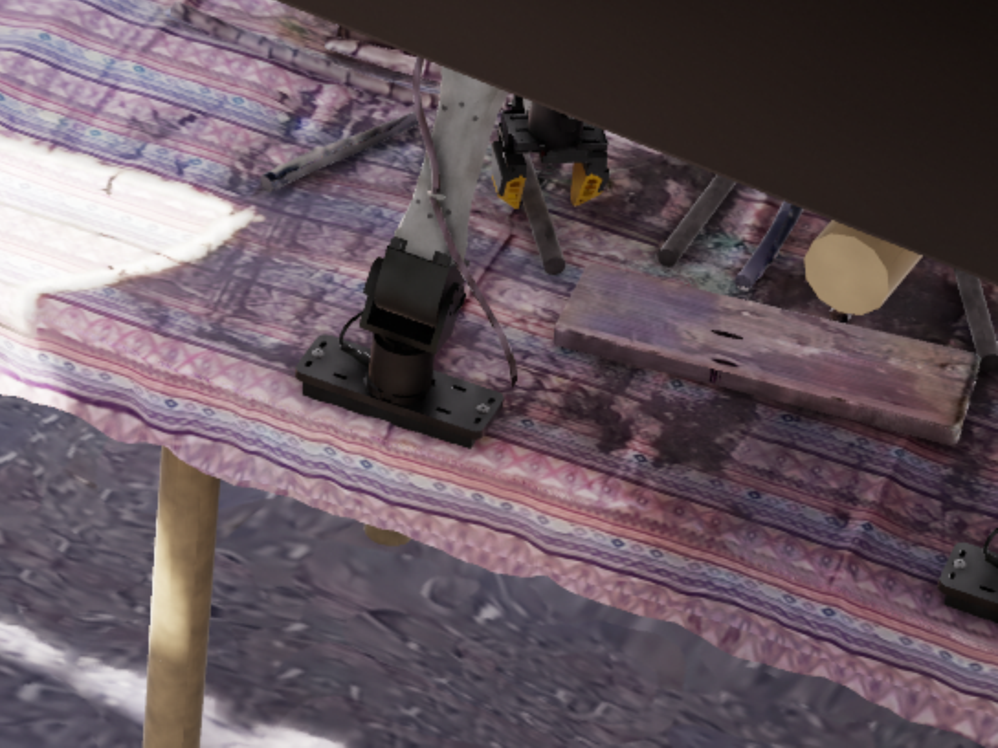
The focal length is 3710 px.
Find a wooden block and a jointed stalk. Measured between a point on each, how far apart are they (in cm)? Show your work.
Wooden block: at (912, 398), depth: about 367.8 cm
Jointed stalk: at (353, 50), depth: about 411.7 cm
Gap across the image: about 67.6 cm
Depth gap = 411.7 - 367.8 = 43.9 cm
Straight-line distance = sqrt(gap across the image^2 + depth gap^2) = sqrt(67.6^2 + 43.9^2) = 80.6 cm
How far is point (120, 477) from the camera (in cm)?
476.8
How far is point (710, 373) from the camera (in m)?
3.699
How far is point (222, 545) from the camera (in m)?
4.674
